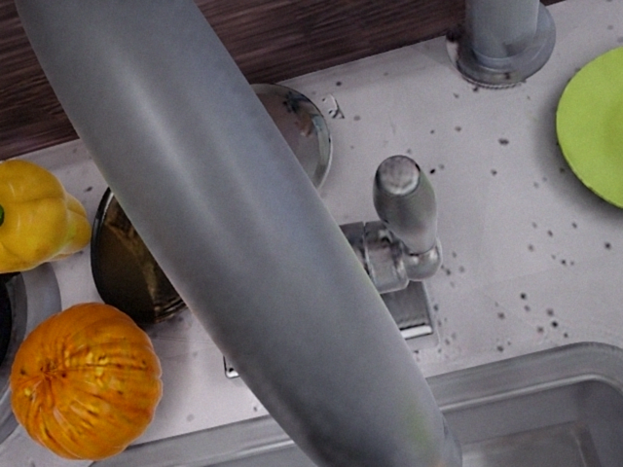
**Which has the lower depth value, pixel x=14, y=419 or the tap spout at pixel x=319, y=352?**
The tap spout at pixel x=319, y=352.

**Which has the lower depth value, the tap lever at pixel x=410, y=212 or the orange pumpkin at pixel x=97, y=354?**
The tap lever.

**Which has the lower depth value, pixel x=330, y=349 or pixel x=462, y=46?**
Pixel x=330, y=349.

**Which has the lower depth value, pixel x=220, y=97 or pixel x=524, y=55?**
Pixel x=220, y=97.

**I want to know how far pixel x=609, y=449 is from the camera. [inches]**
11.6 in.

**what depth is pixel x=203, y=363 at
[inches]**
12.1 in.

